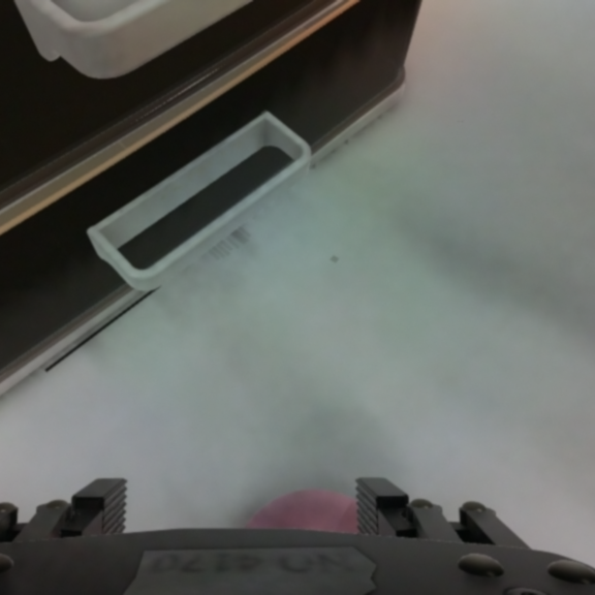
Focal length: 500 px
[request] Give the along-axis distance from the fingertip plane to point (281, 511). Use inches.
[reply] 1.9 in
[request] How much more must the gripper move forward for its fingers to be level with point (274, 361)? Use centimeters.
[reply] 11.3 cm
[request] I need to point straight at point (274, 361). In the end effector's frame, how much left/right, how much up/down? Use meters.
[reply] right by 0.015 m, up by 0.041 m
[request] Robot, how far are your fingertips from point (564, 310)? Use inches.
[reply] 8.2 in
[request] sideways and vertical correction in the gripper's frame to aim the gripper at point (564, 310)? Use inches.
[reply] right by 6.3 in, up by 2.6 in
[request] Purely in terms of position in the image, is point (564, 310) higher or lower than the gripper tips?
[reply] higher
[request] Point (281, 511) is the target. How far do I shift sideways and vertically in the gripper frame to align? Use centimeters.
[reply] right by 1.4 cm, down by 1.1 cm
